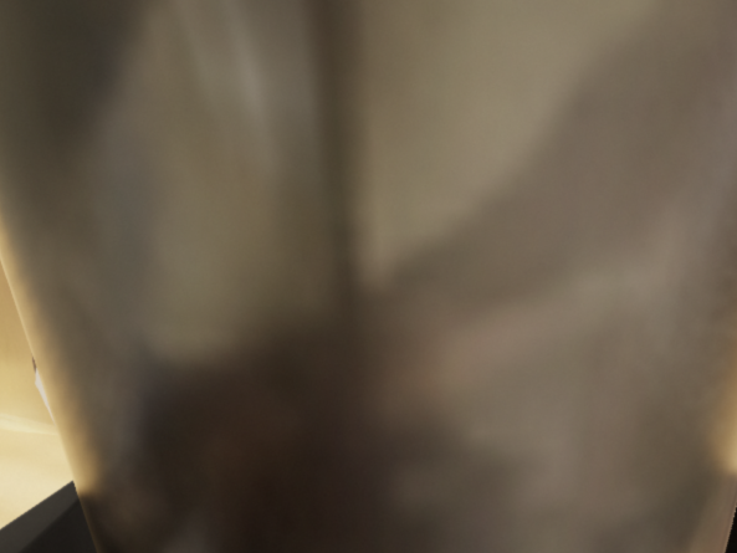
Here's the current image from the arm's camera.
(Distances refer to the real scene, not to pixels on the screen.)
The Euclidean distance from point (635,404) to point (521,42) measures 3 cm.
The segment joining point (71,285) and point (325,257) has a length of 2 cm.
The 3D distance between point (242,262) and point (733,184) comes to 4 cm.
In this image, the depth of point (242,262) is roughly 6 cm.
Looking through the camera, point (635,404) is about 6 cm away.
